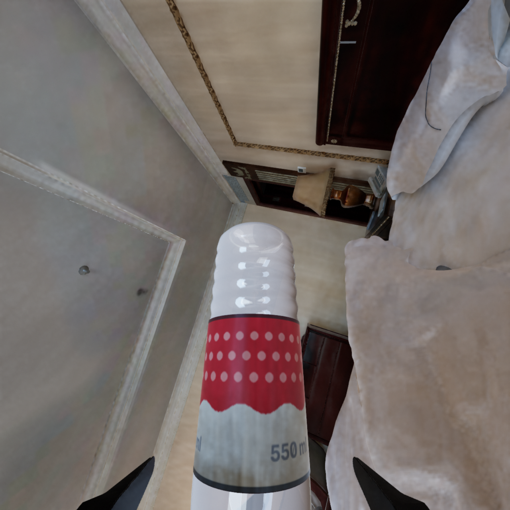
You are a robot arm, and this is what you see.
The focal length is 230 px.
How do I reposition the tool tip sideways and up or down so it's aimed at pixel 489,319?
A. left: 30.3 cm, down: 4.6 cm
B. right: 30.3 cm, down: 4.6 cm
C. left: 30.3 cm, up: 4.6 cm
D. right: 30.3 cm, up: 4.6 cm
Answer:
D
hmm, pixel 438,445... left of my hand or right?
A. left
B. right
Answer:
B
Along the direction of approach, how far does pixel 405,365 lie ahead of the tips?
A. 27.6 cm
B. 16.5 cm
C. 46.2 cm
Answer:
A
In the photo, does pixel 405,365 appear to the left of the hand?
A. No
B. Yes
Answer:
A
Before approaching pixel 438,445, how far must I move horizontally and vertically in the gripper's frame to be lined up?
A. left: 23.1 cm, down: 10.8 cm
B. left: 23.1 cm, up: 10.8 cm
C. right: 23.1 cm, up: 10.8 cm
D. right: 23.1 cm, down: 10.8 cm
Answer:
D
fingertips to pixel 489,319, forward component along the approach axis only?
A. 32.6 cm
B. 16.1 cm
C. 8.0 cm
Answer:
B
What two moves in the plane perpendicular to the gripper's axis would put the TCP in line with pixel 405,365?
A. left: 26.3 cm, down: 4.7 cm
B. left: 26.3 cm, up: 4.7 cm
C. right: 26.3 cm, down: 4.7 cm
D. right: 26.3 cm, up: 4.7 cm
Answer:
C
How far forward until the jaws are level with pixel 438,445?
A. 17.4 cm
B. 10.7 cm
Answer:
A
